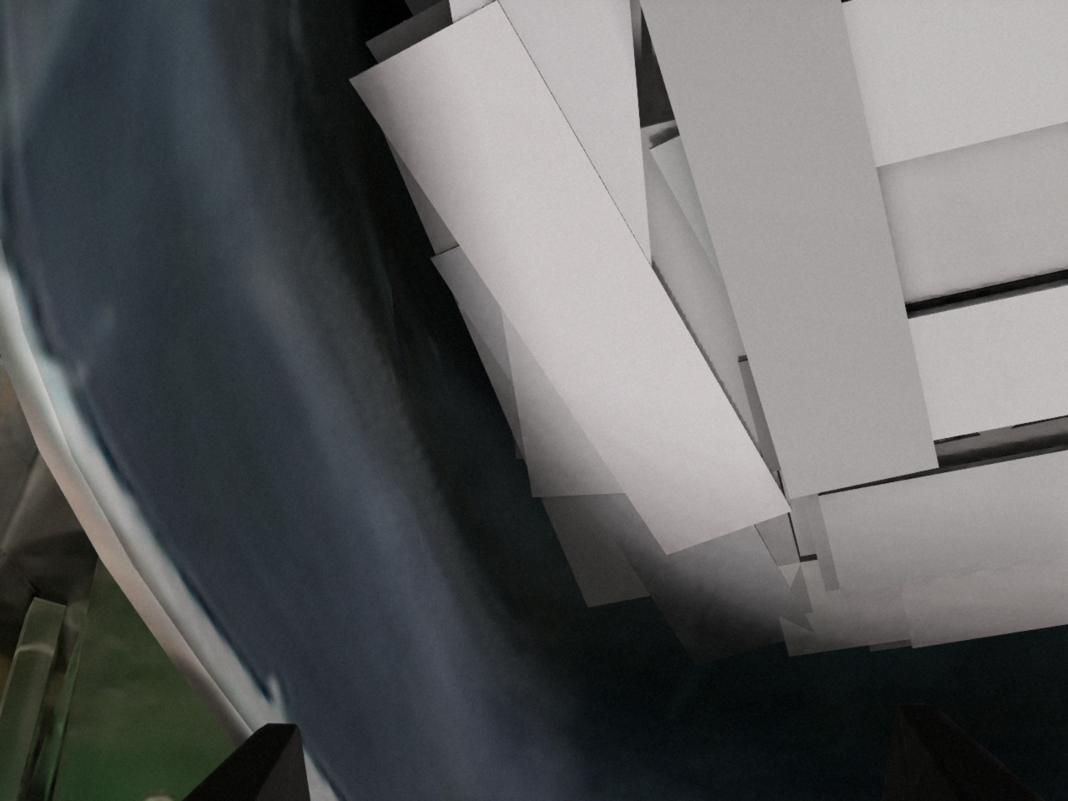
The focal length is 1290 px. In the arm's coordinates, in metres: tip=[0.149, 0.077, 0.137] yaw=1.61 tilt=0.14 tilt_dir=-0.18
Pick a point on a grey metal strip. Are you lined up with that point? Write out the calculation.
Grey metal strip: at (805, 160)
Spot straight below the gripper: (616, 10)
Offset right in the image ≈ 0.039 m
Offset up in the image ≈ -0.028 m
Image right, in the arm's axes = (cos(yaw), sin(yaw)) = (cos(1.61), sin(1.61)) = (-0.039, 0.999)
Image up, in the arm's axes = (-sin(yaw), cos(yaw)) = (-0.999, -0.039)
Move = offset right × image right + offset up × image up = 0.039 × (-0.039, 0.999) + (-0.028) × (-0.999, -0.039) = (0.026, 0.040) m
Target = tip + move = (0.149, 0.077) + (0.026, 0.040) = (0.175, 0.117) m
Distance to move = √(0.026² + 0.040²) = 0.048 m
Lined up (within 0.02 m)? 0.048 ≥ 0.02, so no
